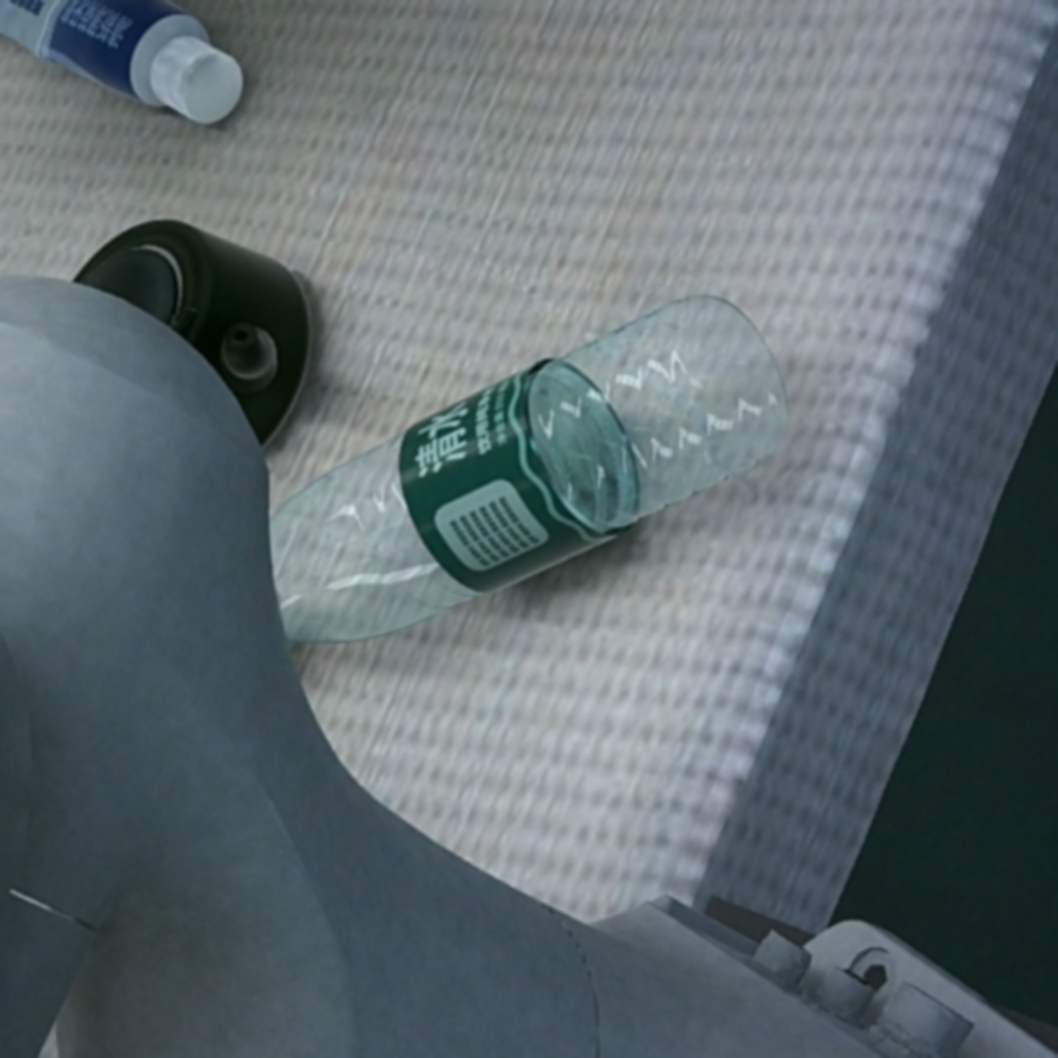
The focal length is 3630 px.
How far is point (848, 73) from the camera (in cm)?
120.9
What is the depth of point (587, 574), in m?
1.189
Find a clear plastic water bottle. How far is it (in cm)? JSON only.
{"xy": [437, 503], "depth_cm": 116.3}
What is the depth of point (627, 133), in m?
1.267
